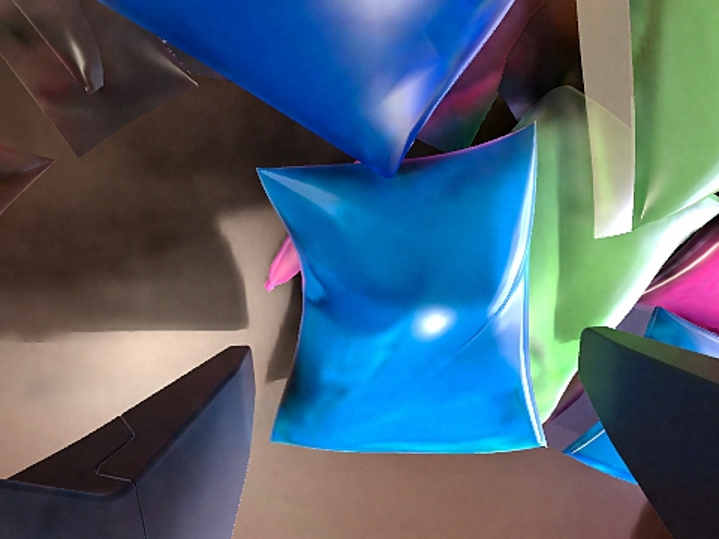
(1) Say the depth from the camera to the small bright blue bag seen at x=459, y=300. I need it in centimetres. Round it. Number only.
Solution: 9
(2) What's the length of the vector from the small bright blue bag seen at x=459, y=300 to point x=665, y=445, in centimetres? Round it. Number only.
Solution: 4
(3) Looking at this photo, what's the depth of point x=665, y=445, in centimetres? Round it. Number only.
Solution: 9
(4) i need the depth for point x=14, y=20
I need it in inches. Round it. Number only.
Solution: 3
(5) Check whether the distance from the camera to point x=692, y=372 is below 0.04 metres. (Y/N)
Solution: N
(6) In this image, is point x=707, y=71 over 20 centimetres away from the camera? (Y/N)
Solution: N
